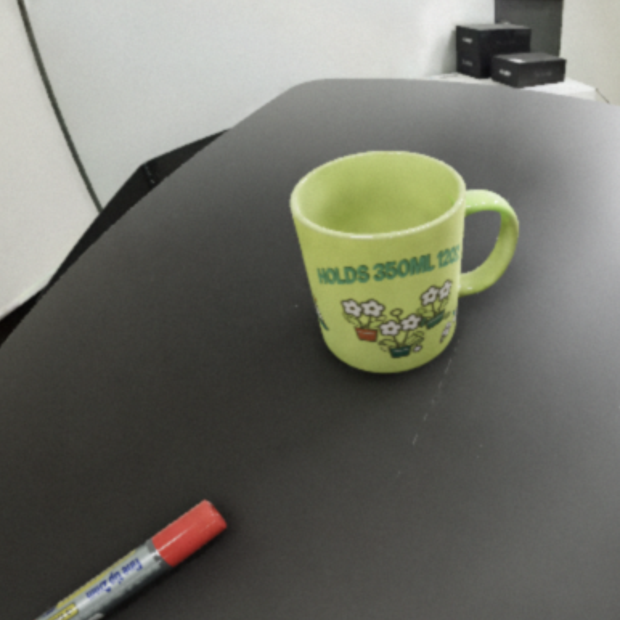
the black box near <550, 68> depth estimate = 0.903 m
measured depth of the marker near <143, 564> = 0.168 m
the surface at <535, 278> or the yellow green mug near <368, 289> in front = The yellow green mug near <368, 289>
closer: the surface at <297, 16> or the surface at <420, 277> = The surface at <420, 277>
